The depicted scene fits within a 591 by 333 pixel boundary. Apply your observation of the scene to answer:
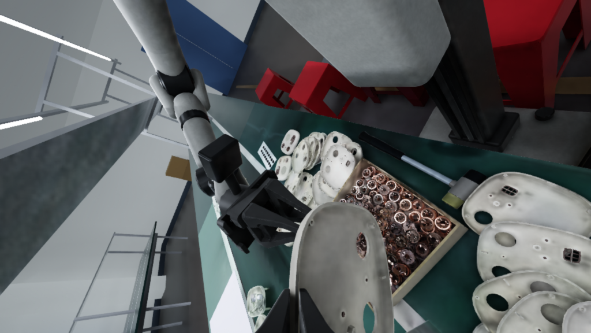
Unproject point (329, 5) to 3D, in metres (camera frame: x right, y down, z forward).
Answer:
(0.043, -0.202, 0.233)

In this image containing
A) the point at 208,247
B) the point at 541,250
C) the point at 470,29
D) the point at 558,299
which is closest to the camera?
the point at 558,299

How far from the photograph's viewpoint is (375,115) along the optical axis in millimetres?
1392

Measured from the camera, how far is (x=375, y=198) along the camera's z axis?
371 millimetres

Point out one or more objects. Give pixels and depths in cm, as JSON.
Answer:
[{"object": "hammer", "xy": [463, 184], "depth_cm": 30.0}, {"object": "white sheet", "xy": [266, 154], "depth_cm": 91.2}]

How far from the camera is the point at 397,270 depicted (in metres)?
0.30

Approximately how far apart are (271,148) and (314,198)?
17.53 inches

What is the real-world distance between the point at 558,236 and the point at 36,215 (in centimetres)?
95.1

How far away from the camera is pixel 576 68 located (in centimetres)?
73.4

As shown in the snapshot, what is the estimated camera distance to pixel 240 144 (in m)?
1.26

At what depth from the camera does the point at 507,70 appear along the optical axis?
628 mm

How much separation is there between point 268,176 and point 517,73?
921 mm

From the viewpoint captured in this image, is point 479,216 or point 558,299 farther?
point 479,216

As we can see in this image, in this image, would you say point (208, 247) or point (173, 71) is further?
point (208, 247)

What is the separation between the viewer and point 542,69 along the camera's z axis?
22.59 inches

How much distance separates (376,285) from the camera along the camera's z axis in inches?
5.76

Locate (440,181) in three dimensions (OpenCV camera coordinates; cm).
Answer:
(27.1, 2.9, 34.6)

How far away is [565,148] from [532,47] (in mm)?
338
